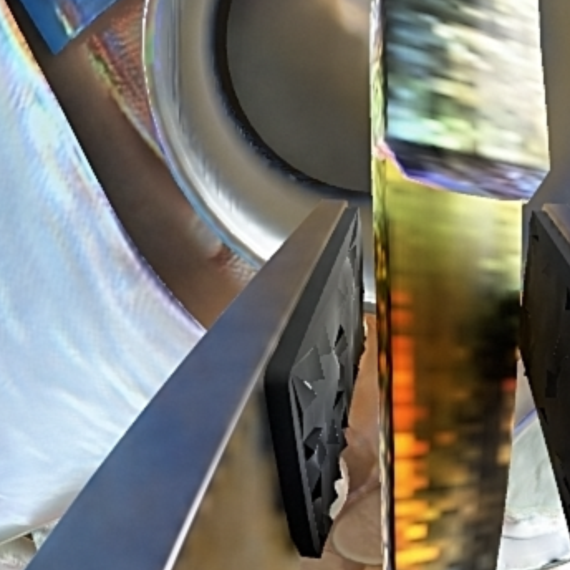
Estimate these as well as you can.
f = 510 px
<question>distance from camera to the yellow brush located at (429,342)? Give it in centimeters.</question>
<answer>7.0 cm</answer>
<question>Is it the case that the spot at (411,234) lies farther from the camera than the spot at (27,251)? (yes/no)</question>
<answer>no</answer>
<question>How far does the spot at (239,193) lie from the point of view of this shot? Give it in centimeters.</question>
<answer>13.1 cm</answer>
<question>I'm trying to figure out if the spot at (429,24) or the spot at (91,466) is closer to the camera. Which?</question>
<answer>the spot at (429,24)</answer>
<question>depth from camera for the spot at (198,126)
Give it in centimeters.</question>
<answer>12.2 cm</answer>
